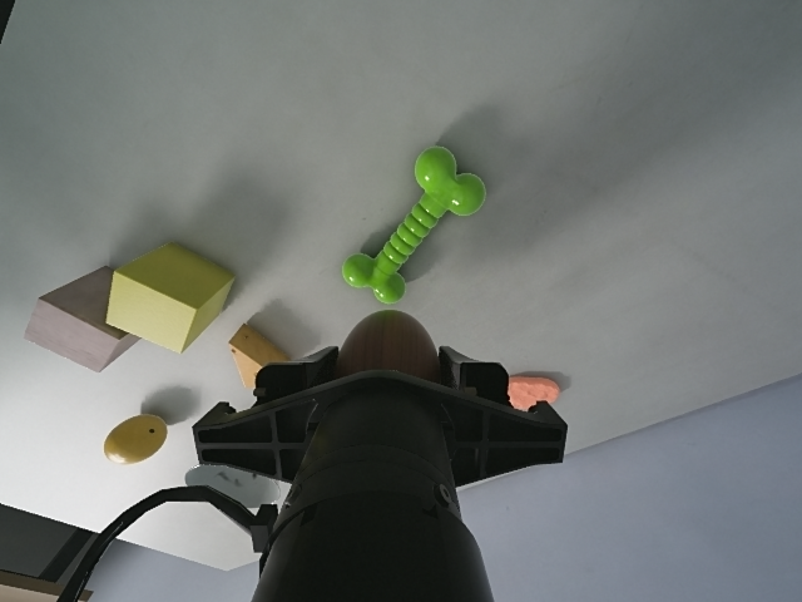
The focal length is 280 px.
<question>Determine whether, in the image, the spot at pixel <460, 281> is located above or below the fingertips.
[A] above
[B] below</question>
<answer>[A] above</answer>
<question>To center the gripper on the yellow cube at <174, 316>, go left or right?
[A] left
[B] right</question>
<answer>[A] left</answer>
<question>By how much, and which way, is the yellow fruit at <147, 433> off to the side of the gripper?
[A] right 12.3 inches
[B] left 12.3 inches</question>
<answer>[B] left 12.3 inches</answer>
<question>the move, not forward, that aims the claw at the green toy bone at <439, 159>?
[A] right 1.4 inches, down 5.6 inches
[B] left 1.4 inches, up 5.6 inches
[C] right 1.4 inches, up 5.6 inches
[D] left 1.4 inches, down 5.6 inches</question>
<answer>[C] right 1.4 inches, up 5.6 inches</answer>
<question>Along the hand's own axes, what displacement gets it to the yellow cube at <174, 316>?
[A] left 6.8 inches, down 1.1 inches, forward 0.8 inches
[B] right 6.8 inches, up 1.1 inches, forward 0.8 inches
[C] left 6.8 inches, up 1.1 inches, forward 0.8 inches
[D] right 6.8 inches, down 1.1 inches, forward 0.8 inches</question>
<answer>[C] left 6.8 inches, up 1.1 inches, forward 0.8 inches</answer>
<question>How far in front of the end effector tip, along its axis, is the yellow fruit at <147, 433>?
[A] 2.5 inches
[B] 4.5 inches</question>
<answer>[B] 4.5 inches</answer>
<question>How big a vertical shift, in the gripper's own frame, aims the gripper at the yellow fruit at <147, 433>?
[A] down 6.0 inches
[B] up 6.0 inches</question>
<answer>[A] down 6.0 inches</answer>
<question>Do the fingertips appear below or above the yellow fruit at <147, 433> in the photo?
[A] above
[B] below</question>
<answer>[A] above</answer>
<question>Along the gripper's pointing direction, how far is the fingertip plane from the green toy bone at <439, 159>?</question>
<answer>0.4 inches.</answer>
